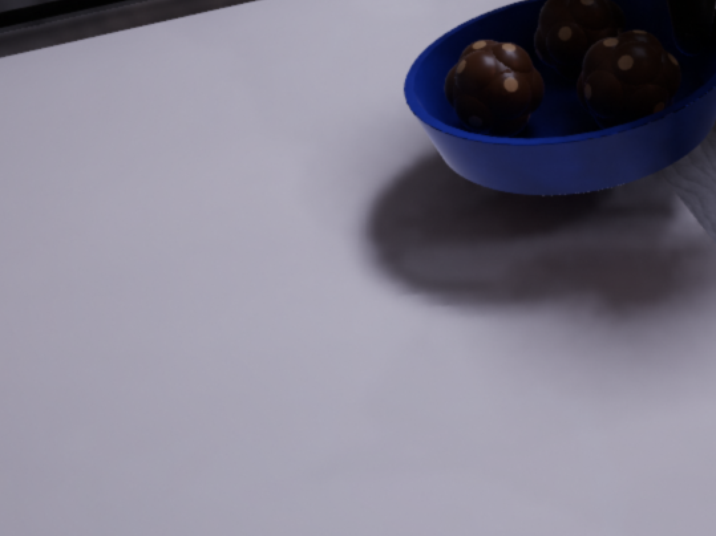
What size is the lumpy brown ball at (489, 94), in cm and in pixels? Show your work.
Physical size ≈ 2.9 cm
Opposite edges: (466, 127), (522, 49)
Size in the image = √((522 − 466)² + (127 − 49)²) = 96 px
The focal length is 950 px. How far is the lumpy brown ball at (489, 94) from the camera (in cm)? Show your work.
Distance from the camera = focal length × physical size / size in the image = 950 × 2.9 / 96 = 28.7 cm
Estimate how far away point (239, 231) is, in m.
0.332
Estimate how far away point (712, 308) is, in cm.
26.6
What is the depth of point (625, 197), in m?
0.315
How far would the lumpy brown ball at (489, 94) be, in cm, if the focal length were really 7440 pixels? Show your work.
Distance from the camera = focal length × physical size / size in the image = 7440 × 2.9 / 96 = 224.8 cm
